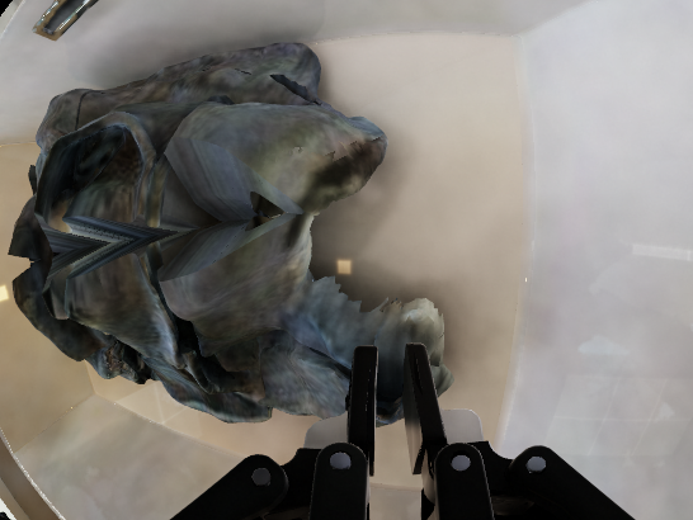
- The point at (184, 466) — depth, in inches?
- about 7.1 inches
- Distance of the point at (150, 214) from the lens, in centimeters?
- about 9.1 centimeters
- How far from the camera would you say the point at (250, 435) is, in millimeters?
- about 184 millimeters
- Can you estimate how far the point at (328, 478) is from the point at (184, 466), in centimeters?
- about 20.9 centimeters
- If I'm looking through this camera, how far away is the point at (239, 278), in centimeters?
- about 9.3 centimeters
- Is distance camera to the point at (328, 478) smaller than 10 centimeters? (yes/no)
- yes
